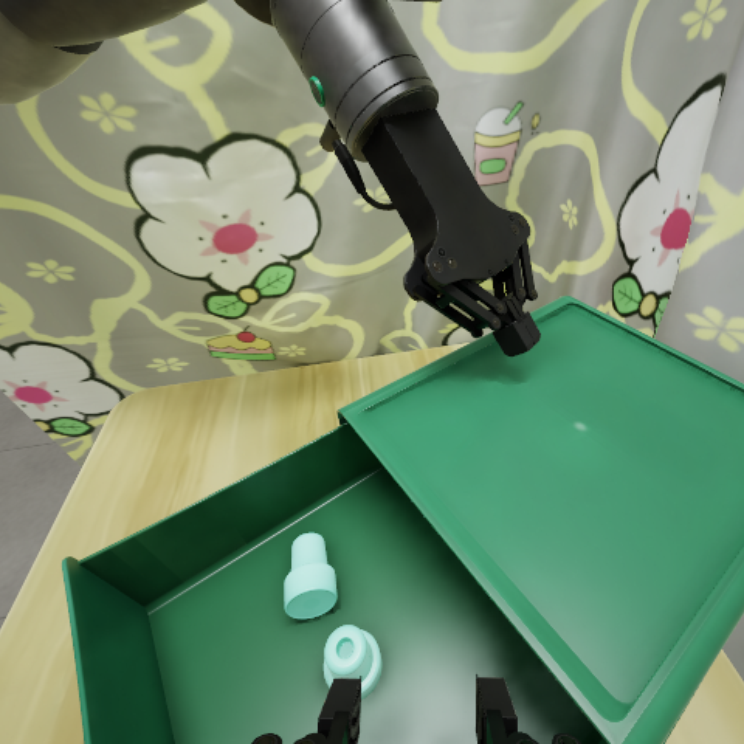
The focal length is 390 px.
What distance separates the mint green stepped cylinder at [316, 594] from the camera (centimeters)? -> 19.9 cm
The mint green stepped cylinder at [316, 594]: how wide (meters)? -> 0.024 m
